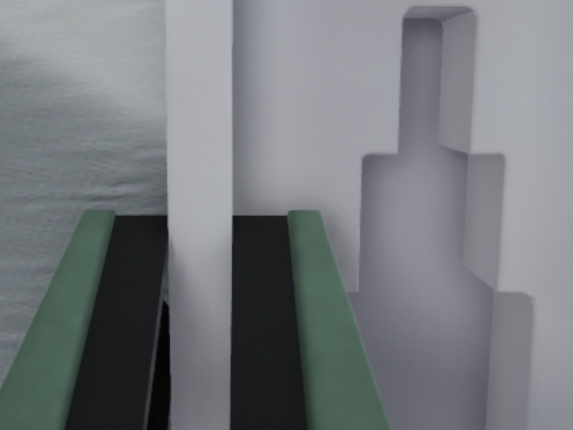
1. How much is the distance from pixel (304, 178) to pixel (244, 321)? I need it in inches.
1.4 in
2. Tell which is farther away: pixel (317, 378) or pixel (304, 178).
pixel (304, 178)
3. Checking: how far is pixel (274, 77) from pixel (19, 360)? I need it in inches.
2.3 in
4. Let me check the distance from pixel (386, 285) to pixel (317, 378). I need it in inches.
2.6 in
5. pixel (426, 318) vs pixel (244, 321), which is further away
pixel (426, 318)
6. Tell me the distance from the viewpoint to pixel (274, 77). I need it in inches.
4.5 in
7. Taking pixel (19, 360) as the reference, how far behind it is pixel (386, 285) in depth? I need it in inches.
2.5 in
